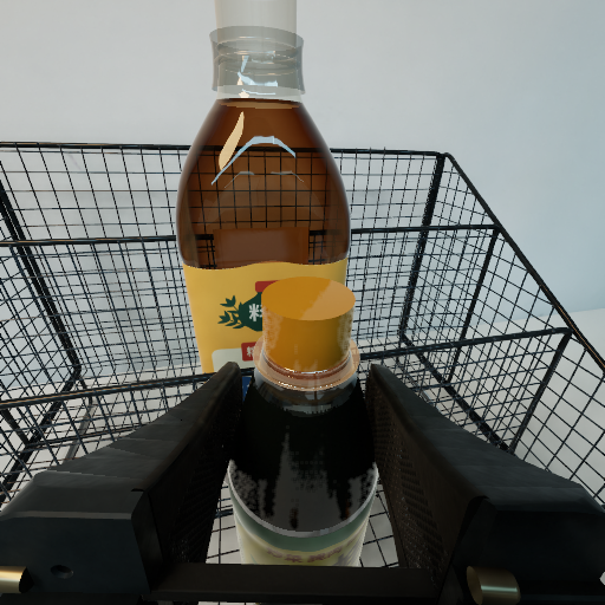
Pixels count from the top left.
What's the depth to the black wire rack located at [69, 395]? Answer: about 12.2 centimetres
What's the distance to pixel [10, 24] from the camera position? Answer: about 20.4 centimetres
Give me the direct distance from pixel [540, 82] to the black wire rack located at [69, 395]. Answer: about 46.5 centimetres
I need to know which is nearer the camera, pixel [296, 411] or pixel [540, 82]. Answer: pixel [296, 411]
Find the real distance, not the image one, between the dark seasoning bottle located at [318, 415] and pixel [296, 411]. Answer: about 0.6 centimetres
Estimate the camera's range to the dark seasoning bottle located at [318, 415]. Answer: about 8.0 centimetres
